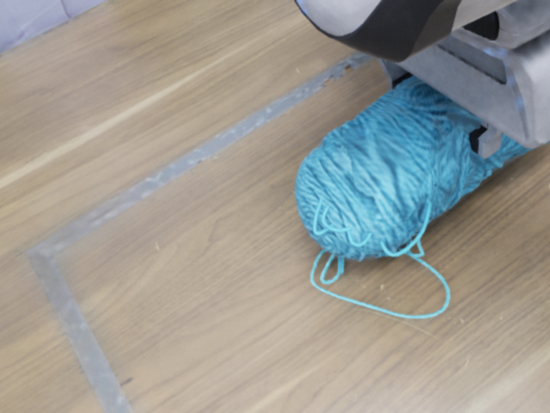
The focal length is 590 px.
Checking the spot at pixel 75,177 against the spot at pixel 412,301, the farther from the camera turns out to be the spot at pixel 75,177.
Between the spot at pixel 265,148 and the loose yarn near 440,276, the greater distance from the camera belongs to the spot at pixel 265,148.
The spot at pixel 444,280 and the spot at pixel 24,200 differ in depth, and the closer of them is the spot at pixel 444,280.
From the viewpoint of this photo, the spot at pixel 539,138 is 345 mm away.
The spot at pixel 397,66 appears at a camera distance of 470 mm.
